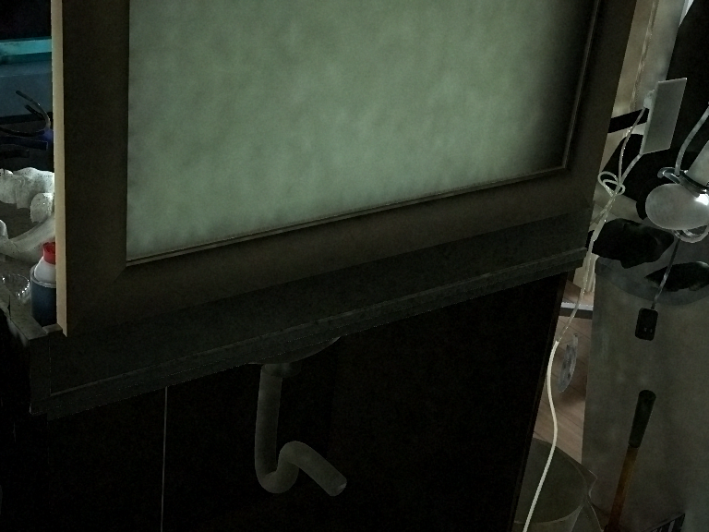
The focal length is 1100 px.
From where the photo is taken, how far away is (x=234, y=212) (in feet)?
4.12

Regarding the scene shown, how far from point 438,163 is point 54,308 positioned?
20.64 inches

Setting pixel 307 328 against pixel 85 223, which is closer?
pixel 85 223

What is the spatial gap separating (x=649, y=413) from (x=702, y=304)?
0.773 feet

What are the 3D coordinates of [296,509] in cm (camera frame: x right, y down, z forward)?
(-11.9, 50.1, 226.9)

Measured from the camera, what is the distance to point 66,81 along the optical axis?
3.444 feet

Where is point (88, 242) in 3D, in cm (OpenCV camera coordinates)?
(-27.6, -2.4, 114.1)

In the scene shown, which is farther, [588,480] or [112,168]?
[588,480]

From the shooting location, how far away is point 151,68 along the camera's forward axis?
1.11m

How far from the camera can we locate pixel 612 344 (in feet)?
7.72

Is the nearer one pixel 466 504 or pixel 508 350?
pixel 508 350

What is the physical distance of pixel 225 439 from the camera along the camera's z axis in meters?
2.15

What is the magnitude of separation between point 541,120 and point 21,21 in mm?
1288

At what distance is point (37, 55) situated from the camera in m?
2.35

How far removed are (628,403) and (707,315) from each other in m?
0.30

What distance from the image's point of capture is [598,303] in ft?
7.90

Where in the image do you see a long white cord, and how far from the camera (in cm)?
(597,228), 180.1 cm

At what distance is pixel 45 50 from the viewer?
232.7 centimetres
